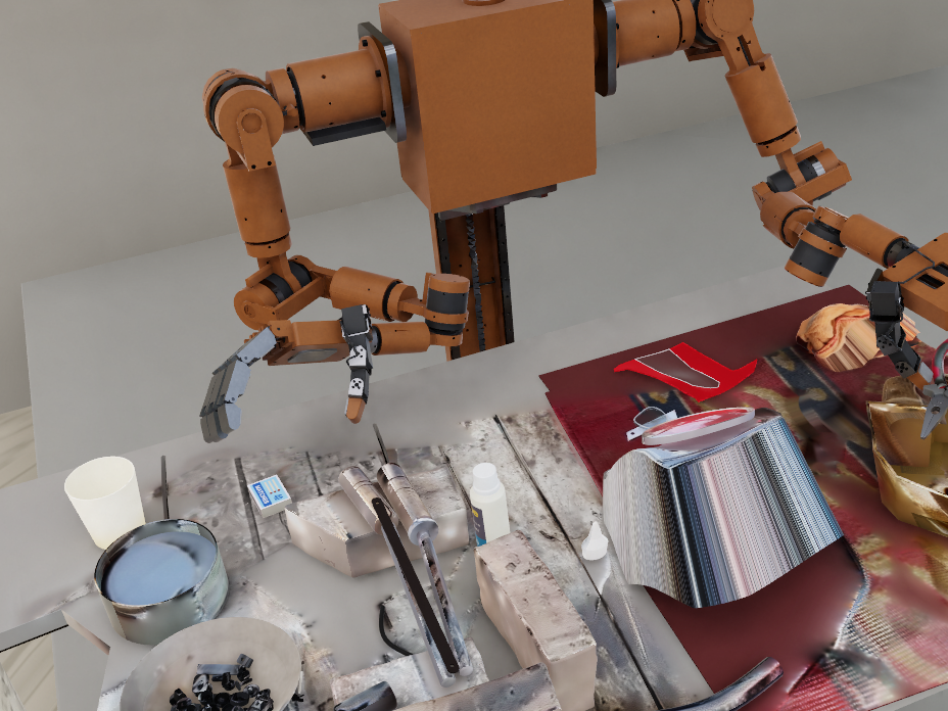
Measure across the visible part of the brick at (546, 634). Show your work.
Real size ≈ 23.5 cm
Endpoints: (486, 543), (594, 706)
Size in pixels = √((594 − 486)² + (706 − 543)²) = 196 px
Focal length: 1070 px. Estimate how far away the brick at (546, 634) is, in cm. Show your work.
Depth = focal length × real size ÷ size in pixels = 1070 × 23.5 ÷ 196 = 128.3 cm
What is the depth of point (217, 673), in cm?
132.9
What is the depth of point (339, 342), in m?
1.565
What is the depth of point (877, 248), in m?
1.497
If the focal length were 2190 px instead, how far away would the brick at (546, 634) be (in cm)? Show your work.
Depth = focal length × real size ÷ size in pixels = 2190 × 23.5 ÷ 196 = 262.6 cm
